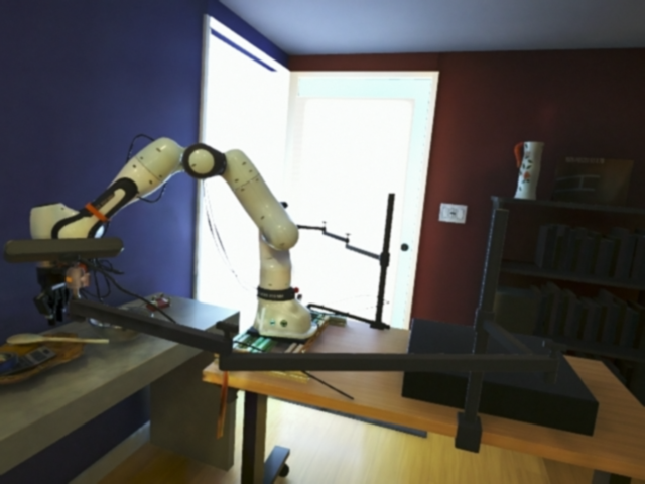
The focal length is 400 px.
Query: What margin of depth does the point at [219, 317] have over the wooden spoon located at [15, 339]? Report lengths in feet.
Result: 1.4
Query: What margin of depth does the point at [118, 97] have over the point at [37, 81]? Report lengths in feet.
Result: 1.0
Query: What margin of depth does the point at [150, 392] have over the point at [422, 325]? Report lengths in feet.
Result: 1.7
